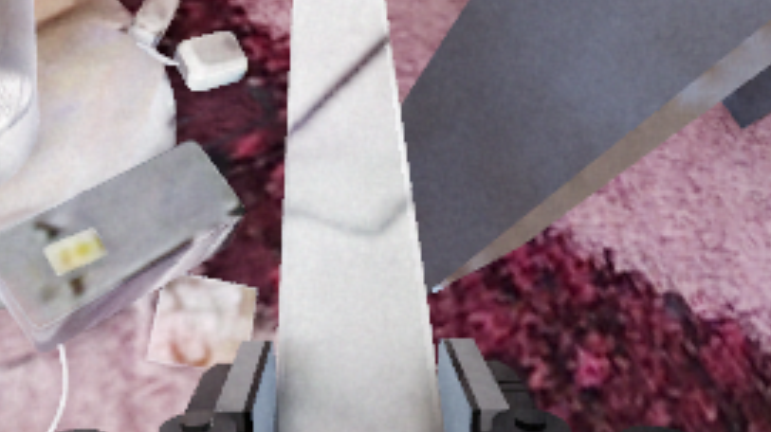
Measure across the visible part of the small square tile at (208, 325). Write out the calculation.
Real size ≈ 8.3 cm
Endpoints: (156, 315), (250, 334)
Size in the image = √((250 − 156)² + (334 − 315)²) = 96 px
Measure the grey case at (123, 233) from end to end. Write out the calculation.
Real size ≈ 20.0 cm
Endpoints: (3, 303), (221, 176)
Size in the image = √((221 − 3)² + (303 − 176)²) = 252 px
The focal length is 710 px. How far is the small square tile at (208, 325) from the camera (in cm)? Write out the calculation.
Depth = focal length × real size ÷ size in the image = 710 × 8.3 ÷ 96 = 61.4 cm
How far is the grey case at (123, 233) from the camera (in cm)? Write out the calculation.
Depth = focal length × real size ÷ size in the image = 710 × 20.0 ÷ 252 = 56.3 cm
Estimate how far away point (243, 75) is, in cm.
73.0
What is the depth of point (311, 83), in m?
0.24
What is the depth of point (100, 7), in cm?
70.5
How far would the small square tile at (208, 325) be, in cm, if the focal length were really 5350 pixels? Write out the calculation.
Depth = focal length × real size ÷ size in the image = 5350 × 8.3 ÷ 96 = 462.6 cm
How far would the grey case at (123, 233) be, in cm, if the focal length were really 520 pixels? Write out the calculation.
Depth = focal length × real size ÷ size in the image = 520 × 20.0 ÷ 252 = 41.3 cm
